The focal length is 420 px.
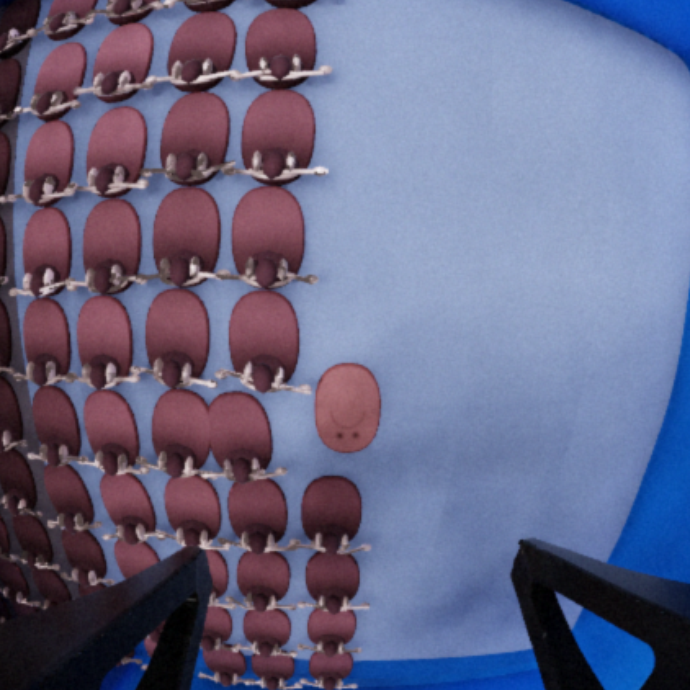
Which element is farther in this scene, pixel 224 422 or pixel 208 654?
pixel 208 654

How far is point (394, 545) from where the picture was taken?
0.17m

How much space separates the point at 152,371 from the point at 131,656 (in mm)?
191

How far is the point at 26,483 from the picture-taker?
15.2cm

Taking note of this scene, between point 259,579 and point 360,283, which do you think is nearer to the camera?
point 360,283

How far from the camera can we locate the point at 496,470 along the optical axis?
163 mm

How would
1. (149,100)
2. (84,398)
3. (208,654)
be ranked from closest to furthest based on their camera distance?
1. (149,100)
2. (84,398)
3. (208,654)

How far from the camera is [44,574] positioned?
16.4 cm

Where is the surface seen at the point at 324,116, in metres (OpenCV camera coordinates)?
(-0.006, -0.080, 0.132)

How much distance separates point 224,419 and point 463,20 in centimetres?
18.0

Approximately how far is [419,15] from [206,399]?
0.17 metres

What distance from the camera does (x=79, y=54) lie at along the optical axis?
0.378 ft

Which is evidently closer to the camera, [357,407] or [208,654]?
[357,407]

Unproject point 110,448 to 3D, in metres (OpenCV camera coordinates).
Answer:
(-0.096, 0.041, 0.148)

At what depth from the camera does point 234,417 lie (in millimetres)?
150

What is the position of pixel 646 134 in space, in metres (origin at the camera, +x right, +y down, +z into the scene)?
(0.132, -0.096, 0.136)

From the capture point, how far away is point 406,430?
0.16 m

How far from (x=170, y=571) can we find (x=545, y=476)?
157mm

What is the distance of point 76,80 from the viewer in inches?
4.64

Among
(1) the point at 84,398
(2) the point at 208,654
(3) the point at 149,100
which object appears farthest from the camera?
(2) the point at 208,654

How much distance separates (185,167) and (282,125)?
0.04m

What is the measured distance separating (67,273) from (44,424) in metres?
0.07

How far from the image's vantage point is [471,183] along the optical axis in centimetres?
13.9
